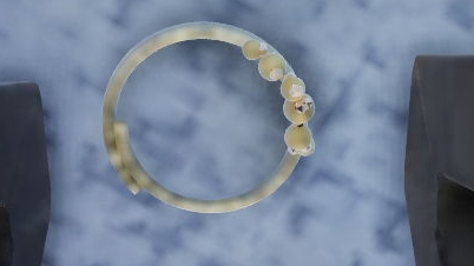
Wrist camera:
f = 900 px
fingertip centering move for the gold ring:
12 millimeters to the left / 6 millimeters down
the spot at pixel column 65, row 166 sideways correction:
18 millimeters to the left
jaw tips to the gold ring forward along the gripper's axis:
6 millimeters
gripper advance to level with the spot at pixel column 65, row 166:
7 millimeters
